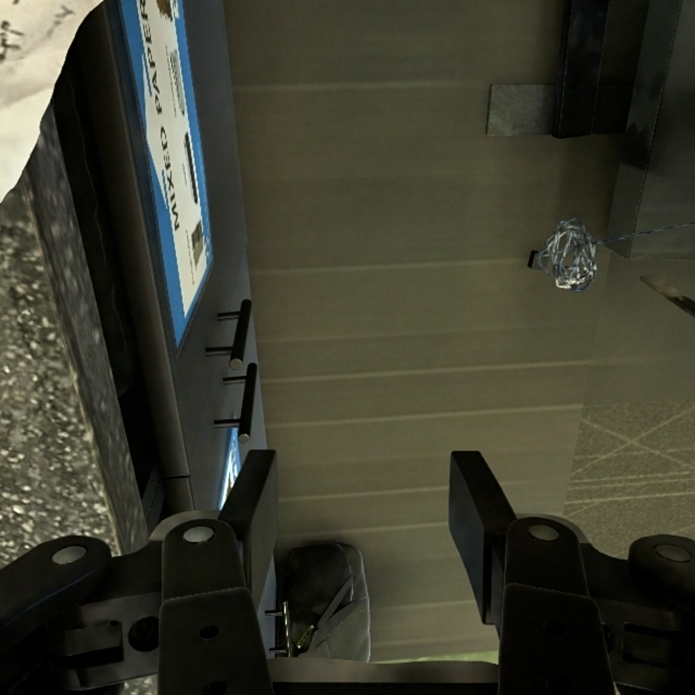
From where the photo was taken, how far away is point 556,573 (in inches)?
3.39

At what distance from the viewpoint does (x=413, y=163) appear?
3.340 feet

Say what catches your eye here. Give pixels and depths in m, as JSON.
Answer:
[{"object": "cabinet door", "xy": [158, 87], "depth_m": 0.397}]

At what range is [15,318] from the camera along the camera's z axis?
18.7 centimetres

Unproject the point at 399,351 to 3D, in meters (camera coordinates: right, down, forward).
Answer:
(0.104, 0.008, 1.178)

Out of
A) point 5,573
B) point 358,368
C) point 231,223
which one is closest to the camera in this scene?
point 5,573

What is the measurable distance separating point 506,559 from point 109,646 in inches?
2.50

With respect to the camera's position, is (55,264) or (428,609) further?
(428,609)

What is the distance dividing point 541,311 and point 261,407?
0.585 m

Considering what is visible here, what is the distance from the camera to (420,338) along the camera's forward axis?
3.835ft

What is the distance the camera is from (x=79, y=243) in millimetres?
209

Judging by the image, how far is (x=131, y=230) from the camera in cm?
35.5

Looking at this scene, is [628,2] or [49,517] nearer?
[49,517]

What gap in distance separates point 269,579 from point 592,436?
2.507ft

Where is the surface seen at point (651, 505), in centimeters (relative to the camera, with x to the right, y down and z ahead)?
(73.7, 38.4, 142.3)

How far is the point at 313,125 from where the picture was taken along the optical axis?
97.8 cm

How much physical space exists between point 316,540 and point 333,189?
0.814 metres

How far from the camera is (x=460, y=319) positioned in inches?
45.59
